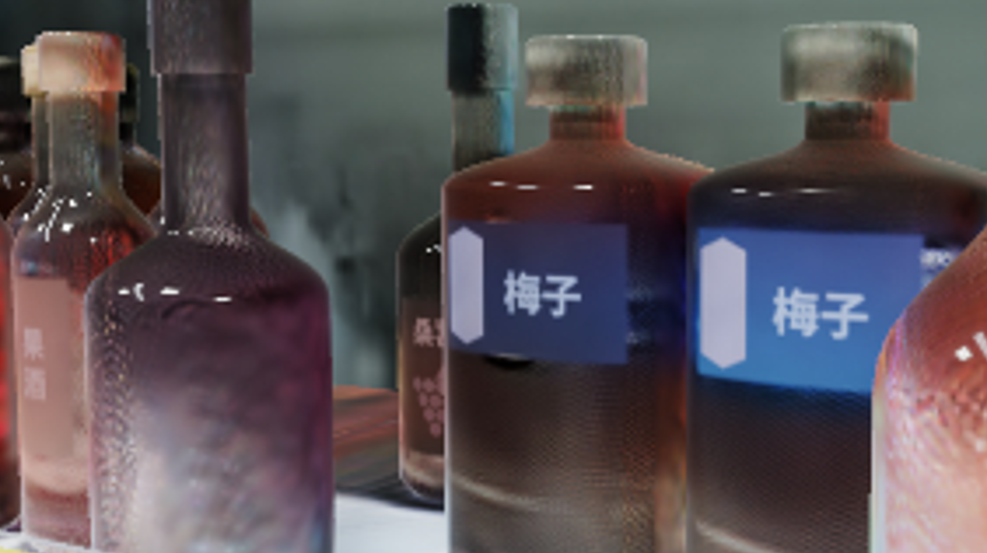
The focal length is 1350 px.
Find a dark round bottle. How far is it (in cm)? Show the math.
Position in the image: (239, 467)
Opposite edges: (94, 279), (321, 274)
Span in pixels = sqrt((321 - 94)**2 + (279 - 274)**2) = 227 px
Real span ~ 6.1 cm
Distance from the camera = focal length * real span / span in pixels = 1350 * 6.1 / 227 = 36.3 cm
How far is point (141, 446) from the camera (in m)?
0.356
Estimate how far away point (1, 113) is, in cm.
55.4
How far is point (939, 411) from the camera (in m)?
0.227
